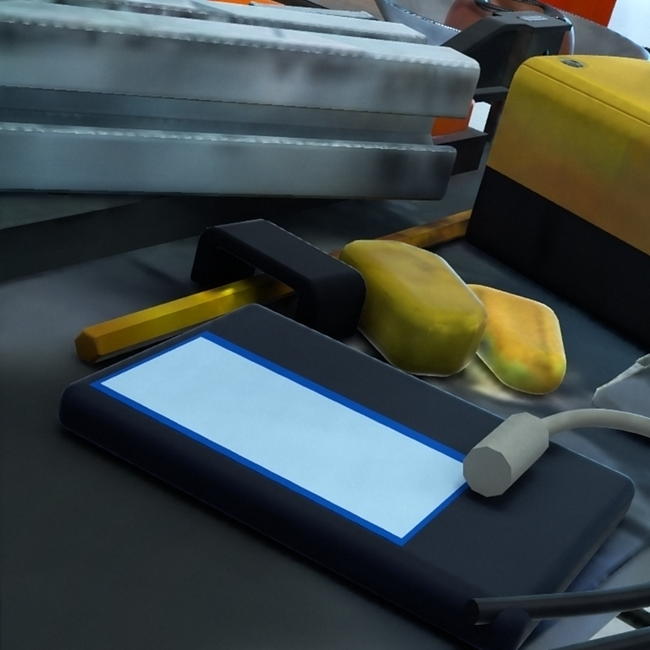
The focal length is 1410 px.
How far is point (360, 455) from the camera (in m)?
0.247
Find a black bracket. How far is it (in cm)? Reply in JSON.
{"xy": [321, 294], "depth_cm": 30.0}
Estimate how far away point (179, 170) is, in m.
0.329
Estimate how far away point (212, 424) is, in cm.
24.4
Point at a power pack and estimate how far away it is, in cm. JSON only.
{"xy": [308, 459], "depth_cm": 24.1}
